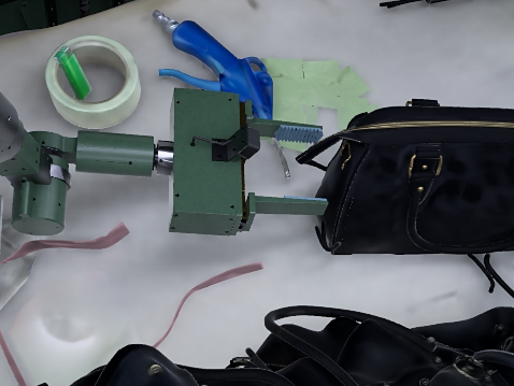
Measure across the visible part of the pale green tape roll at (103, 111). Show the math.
Physical size ≈ 11.1 cm
Edge pixels: (79, 36), (109, 126)
Size in the image = √((109 - 79)² + (126 - 36)²) = 95 px
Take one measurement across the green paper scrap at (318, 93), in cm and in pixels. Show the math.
Physical size ≈ 4.4 cm
Edge pixels: (303, 91), (338, 96)
Size in the image = √((338 - 303)² + (96 - 91)²) = 35 px
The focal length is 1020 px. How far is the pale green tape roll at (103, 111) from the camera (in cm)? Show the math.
Distance = focal length · physical size / size in the image = 1020 · 11.1 / 95 = 119.2 cm
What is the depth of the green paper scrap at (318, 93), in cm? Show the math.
Distance = focal length · physical size / size in the image = 1020 · 4.4 / 35 = 128.2 cm
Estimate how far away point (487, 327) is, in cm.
109.6
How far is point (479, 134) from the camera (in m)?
1.026
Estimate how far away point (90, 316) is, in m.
1.126
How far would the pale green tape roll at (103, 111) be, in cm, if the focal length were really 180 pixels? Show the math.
Distance = focal length · physical size / size in the image = 180 · 11.1 / 95 = 21.0 cm
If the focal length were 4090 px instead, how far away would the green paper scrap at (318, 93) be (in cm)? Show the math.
Distance = focal length · physical size / size in the image = 4090 · 4.4 / 35 = 514.2 cm
